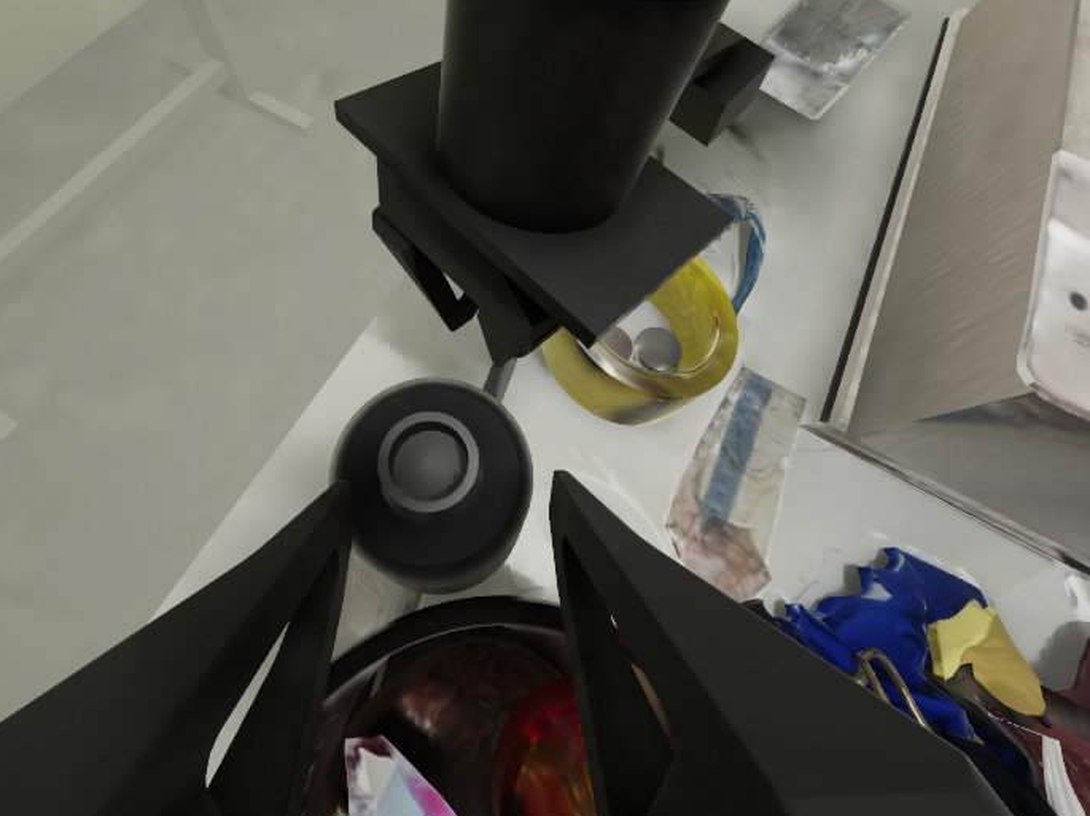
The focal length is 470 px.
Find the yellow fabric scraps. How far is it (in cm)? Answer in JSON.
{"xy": [974, 641], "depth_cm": 21.8}
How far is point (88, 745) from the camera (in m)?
0.04
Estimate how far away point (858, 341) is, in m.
0.28
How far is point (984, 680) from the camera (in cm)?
20.9
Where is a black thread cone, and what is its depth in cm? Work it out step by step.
Location: (436, 532)
Endpoints: (384, 575), (478, 388)
Span in the image = √((478 - 384)² + (575 - 388)²) = 209 px
True span ≈ 5.8 cm
Depth = focal length × true span / span in the image = 470 × 5.8 / 209 = 13.0 cm
